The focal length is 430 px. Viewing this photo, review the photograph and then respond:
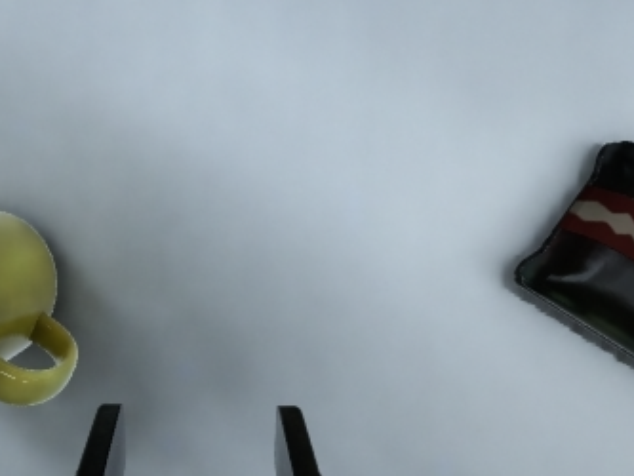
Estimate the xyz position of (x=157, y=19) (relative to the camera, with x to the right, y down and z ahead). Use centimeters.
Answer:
(-9.4, -13.0, 22.5)

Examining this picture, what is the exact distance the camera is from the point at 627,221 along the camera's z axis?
240mm

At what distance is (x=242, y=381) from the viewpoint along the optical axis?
0.258m

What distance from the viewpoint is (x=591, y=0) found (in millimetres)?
255

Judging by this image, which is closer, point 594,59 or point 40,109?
point 40,109

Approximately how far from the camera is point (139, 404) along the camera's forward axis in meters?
0.253

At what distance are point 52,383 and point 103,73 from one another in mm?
169

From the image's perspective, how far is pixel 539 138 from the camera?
0.260 meters

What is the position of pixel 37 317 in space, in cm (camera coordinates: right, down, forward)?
(-15.1, 4.3, 21.4)

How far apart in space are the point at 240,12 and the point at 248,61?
0.030m

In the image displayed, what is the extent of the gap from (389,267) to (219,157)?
0.110m

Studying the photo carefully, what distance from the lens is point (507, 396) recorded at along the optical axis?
0.275 m

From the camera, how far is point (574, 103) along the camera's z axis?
260 millimetres

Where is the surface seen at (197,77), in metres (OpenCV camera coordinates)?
(-0.070, -0.094, 0.233)

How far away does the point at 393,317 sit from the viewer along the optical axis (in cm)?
26.3

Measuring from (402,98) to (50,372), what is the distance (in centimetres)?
22.4

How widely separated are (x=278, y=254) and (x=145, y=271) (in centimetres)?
7.8

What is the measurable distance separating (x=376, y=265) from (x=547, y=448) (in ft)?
0.395

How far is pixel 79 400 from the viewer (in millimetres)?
248
